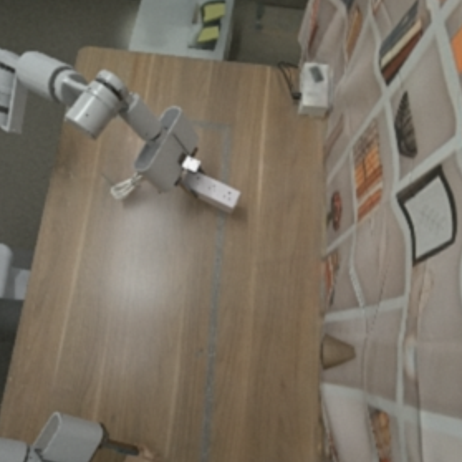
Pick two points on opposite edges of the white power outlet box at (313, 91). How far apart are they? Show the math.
Actual size ≈ 15.0 cm
Edges: (313, 115), (315, 63)
Size in pixels = √((315 - 313)² + (115 - 63)²) = 52 px
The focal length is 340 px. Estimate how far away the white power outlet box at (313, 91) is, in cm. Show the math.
Distance = focal length × actual size / size in pixels = 340 × 15.0 / 52 = 98.1 cm
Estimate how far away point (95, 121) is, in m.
0.558
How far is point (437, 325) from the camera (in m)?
0.402
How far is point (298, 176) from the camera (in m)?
0.927
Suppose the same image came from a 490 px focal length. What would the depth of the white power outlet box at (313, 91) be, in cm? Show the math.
Distance = focal length × actual size / size in pixels = 490 × 15.0 / 52 = 141.3 cm
